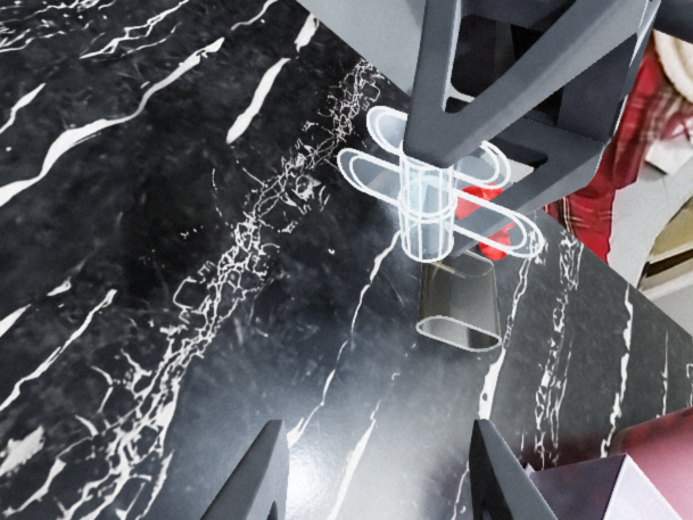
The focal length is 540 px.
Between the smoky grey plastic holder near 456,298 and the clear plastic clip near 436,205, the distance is 11 centimetres.
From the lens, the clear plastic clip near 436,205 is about 16 centimetres away.
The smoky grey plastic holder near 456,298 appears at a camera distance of 27 centimetres.
